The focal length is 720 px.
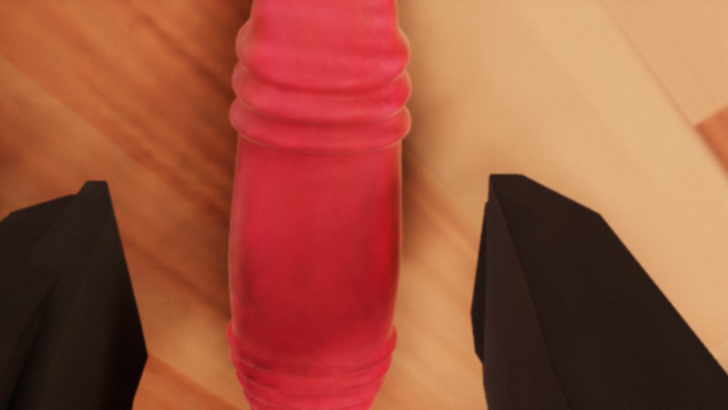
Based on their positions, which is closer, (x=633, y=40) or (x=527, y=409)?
(x=527, y=409)

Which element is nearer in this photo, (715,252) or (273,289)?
(273,289)

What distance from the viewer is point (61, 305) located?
0.064m

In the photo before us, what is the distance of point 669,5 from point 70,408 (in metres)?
0.078

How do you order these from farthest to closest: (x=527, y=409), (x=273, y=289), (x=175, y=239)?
1. (x=175, y=239)
2. (x=273, y=289)
3. (x=527, y=409)

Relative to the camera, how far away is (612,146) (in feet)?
0.322

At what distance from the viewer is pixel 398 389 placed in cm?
12.9

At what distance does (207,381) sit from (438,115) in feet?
0.217

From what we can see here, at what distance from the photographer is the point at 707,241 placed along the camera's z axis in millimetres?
108

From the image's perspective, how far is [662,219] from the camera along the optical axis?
10.6 centimetres

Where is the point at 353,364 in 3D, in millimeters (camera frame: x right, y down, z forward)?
(-1, 22, 98)

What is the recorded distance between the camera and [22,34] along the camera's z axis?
0.089 metres

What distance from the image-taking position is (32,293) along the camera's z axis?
64 millimetres

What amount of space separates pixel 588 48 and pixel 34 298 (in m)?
0.068

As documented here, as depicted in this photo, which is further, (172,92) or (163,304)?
(163,304)

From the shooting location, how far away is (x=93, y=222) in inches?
2.90

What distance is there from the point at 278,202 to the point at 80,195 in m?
0.021

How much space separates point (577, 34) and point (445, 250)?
0.037 metres

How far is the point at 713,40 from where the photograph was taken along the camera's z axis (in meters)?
0.089

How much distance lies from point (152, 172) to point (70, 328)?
0.133ft

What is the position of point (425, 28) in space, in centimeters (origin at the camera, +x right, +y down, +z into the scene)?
(0.7, -2.1, 8.8)

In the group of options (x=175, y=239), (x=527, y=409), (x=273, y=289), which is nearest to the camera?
(x=527, y=409)

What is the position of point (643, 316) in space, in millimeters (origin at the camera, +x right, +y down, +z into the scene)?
(24, 9, 61)
